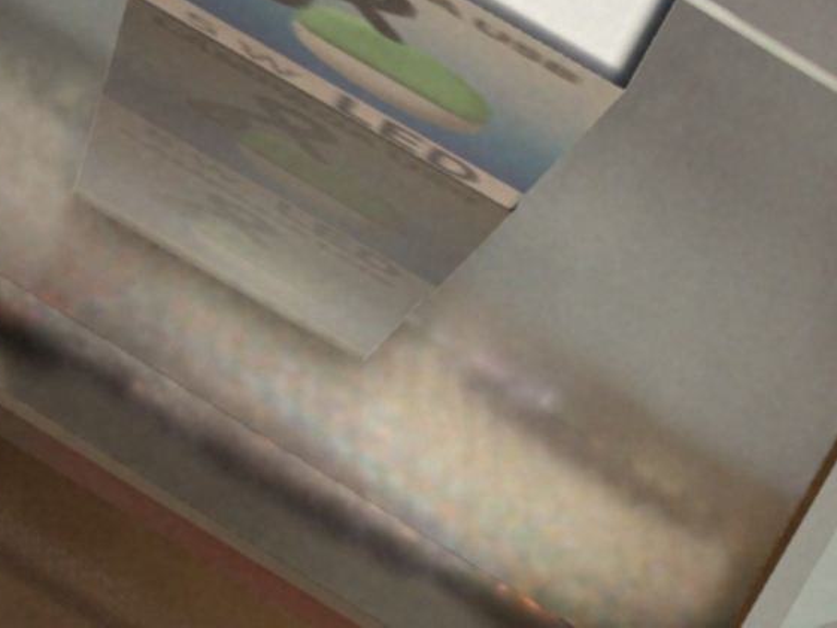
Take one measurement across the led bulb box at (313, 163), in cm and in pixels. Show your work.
Actual size ~ 6.0 cm
Opposite edges: (111, 55), (475, 250)
Size in pixels = sqrt((475 - 111)**2 + (250 - 55)**2) = 413 px
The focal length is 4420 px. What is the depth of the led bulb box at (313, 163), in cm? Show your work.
Distance = focal length * actual size / size in pixels = 4420 * 6.0 / 413 = 64.2 cm
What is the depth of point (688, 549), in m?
0.779
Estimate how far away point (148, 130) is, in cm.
67.9
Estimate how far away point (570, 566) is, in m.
0.777
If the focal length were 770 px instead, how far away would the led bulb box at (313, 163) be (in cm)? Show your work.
Distance = focal length * actual size / size in pixels = 770 * 6.0 / 413 = 11.2 cm
